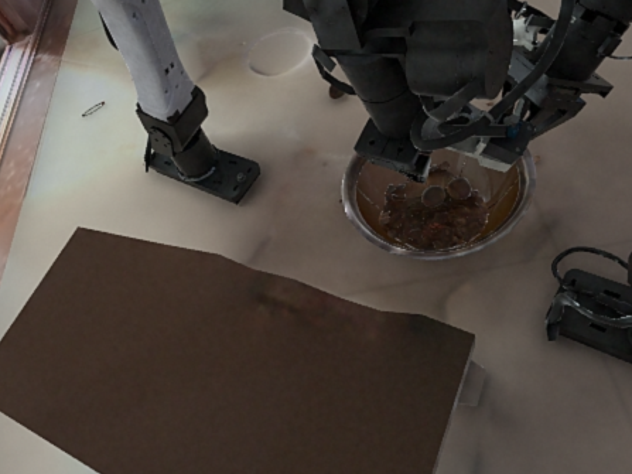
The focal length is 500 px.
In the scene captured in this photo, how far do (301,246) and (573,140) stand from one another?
36.6 cm

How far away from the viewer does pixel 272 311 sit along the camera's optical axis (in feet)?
1.338

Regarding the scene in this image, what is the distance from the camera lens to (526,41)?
1.707 feet

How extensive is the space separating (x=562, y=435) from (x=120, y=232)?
64.1 cm

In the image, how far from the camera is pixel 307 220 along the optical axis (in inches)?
27.07

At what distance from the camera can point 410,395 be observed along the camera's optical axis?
0.347 meters

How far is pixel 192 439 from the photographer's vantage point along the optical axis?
366 mm

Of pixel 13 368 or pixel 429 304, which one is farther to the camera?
pixel 429 304

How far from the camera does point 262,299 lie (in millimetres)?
417

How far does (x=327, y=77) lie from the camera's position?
0.481m

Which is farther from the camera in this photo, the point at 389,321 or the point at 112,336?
the point at 112,336

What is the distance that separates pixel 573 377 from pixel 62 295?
1.680ft

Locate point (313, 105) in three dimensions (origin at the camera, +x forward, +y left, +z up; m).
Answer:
(0.809, 0.007, 0.210)

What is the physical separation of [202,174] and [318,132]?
189mm

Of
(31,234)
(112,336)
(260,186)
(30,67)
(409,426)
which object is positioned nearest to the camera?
(409,426)

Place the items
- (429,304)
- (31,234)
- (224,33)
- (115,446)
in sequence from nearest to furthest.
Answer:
(115,446) → (429,304) → (31,234) → (224,33)

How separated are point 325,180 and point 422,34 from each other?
14.59 inches

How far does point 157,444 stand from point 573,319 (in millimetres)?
410

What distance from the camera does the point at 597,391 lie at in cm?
49.1

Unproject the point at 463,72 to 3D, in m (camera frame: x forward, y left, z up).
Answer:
(0.355, -0.100, 0.112)

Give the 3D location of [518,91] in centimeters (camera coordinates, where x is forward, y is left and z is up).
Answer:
(41.1, -15.9, 11.4)

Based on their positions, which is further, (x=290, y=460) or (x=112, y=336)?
(x=112, y=336)

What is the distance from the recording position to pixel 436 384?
0.347m
